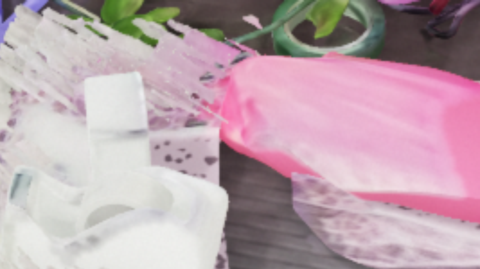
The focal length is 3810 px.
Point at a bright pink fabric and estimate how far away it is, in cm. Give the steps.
Pixel: (373, 124)
Opposite edges: (383, 202), (411, 64)
Span in pixels = sqrt((411 - 383)**2 + (202 - 64)**2) = 141 px
Real span ~ 7.3 cm
Distance = focal length * real span / span in pixels = 3810 * 7.3 / 141 = 197.3 cm
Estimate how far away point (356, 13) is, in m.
2.00
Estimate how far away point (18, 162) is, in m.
1.90
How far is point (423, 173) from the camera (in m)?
1.86
